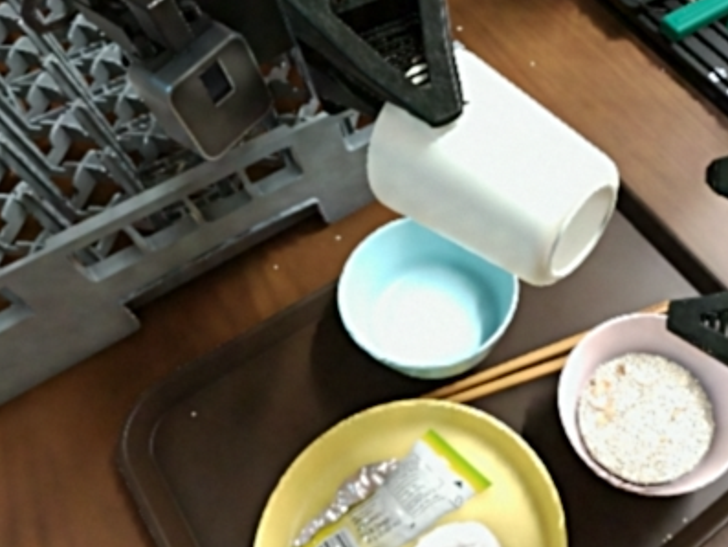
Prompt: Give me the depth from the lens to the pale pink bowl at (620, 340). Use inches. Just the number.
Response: 16.3

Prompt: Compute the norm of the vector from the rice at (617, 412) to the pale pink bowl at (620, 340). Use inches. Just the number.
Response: 1.9

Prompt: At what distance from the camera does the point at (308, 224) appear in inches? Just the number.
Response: 22.0

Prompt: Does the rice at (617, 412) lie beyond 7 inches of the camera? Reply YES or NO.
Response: YES

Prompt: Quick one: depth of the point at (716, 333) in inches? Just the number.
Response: 9.9

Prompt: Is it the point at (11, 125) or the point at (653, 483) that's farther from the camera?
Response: point at (11, 125)

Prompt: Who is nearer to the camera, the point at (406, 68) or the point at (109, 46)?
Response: point at (406, 68)

